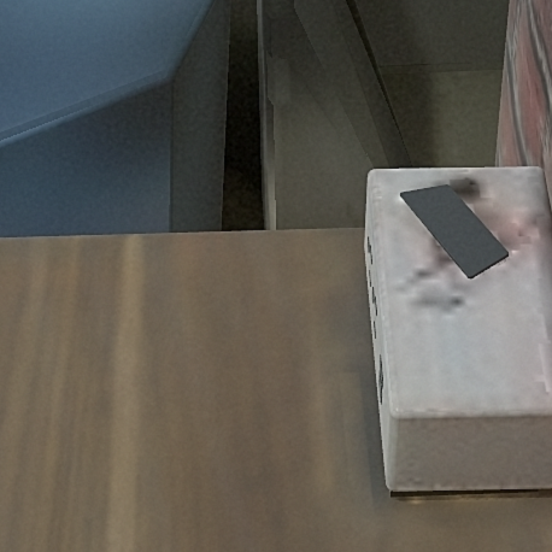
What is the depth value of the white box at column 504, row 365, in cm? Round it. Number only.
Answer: 90
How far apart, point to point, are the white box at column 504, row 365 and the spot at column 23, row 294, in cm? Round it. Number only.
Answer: 21
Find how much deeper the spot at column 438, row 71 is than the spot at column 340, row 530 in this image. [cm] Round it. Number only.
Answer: 160
